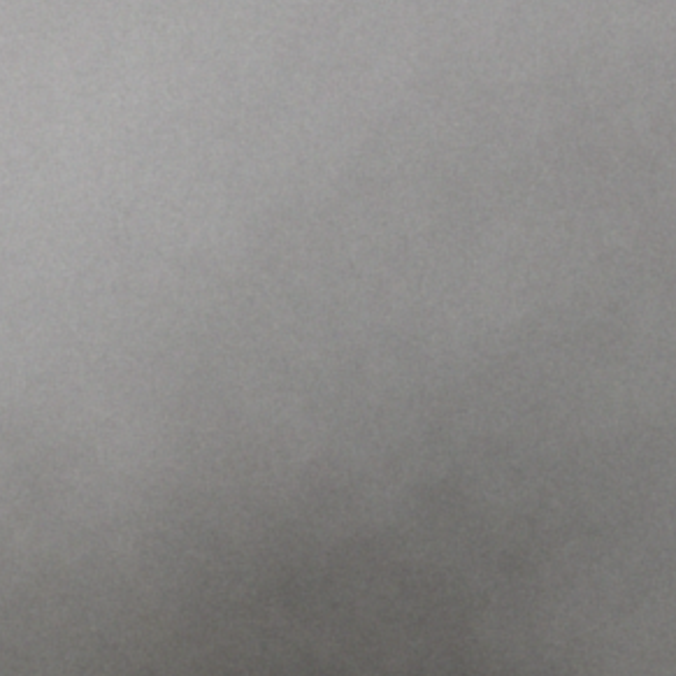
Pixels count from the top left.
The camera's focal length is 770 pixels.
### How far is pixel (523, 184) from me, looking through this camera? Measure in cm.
15.2

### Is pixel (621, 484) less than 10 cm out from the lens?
no

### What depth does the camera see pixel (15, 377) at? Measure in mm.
188

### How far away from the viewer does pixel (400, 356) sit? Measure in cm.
16.7

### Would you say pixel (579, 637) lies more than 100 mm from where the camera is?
yes

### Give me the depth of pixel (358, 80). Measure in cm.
15.3

